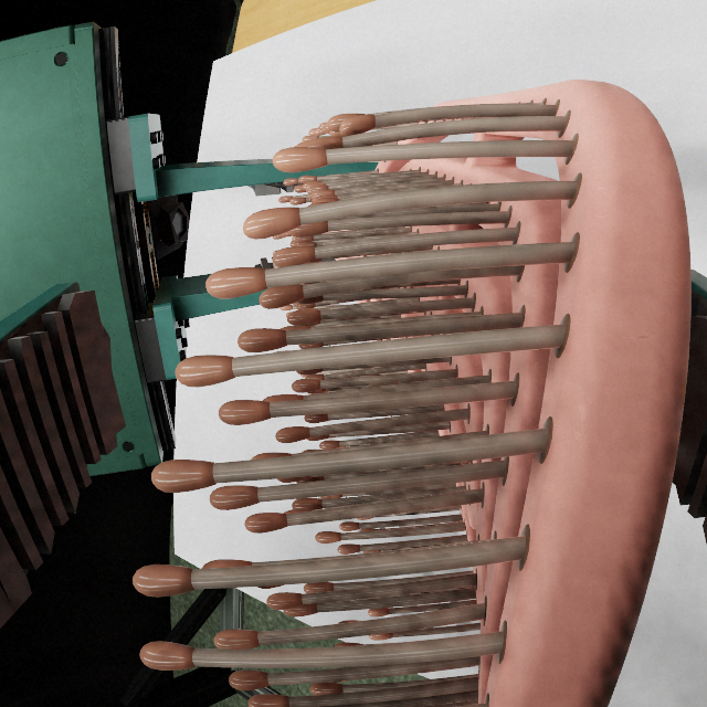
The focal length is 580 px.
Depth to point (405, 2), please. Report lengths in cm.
approximately 36.9 cm

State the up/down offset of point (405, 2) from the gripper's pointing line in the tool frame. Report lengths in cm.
11.2 cm up

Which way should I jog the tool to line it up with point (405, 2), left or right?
right

